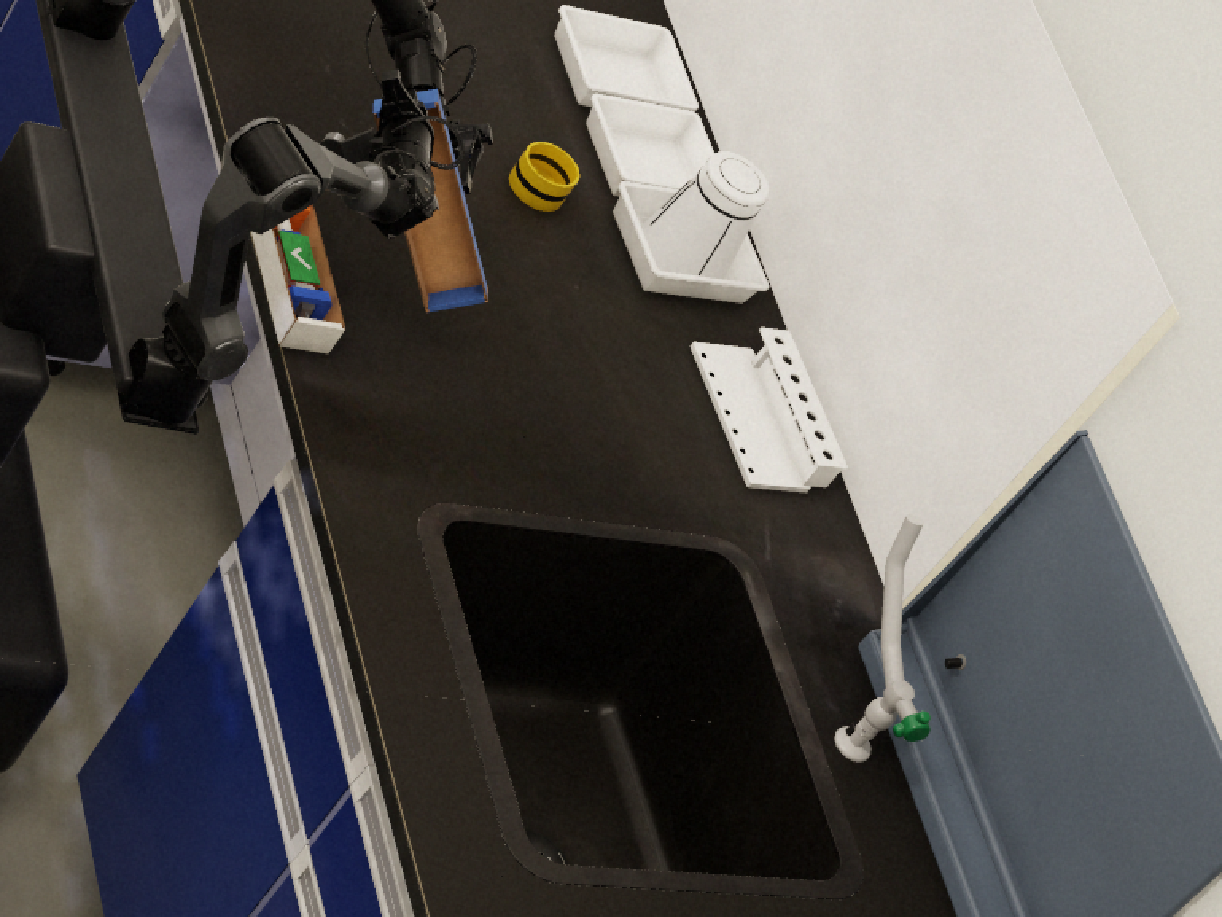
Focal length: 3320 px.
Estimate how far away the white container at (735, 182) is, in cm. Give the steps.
Real size: about 9.3 cm
Opposite edges: (705, 164), (760, 206)
Apparent size = sqrt((760 - 705)^2 + (206 - 164)^2) = 69 px
Distance = focal length * real size / apparent size = 3320 * 9.3 / 69 = 447.5 cm
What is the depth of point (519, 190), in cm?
446.3
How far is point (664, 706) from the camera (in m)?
4.308
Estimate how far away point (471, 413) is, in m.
4.140
